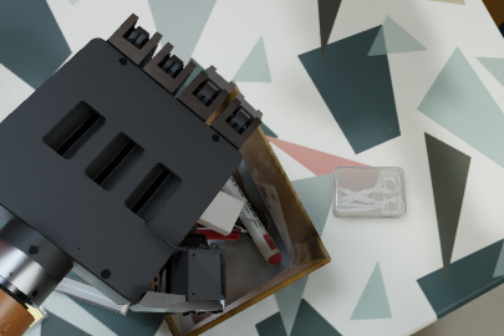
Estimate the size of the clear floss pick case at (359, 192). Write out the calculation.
True size ≈ 8.3 cm
Opposite edges: (332, 192), (405, 192)
Size in the image = 405 − 332 = 73 px
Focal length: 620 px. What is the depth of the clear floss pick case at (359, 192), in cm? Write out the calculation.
Depth = focal length × true size ÷ size in the image = 620 × 8.3 ÷ 73 = 70.5 cm
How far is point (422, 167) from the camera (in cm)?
73.6
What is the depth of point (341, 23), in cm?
78.3
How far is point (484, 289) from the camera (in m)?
0.702
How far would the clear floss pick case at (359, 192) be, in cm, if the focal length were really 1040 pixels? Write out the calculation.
Depth = focal length × true size ÷ size in the image = 1040 × 8.3 ÷ 73 = 118.2 cm
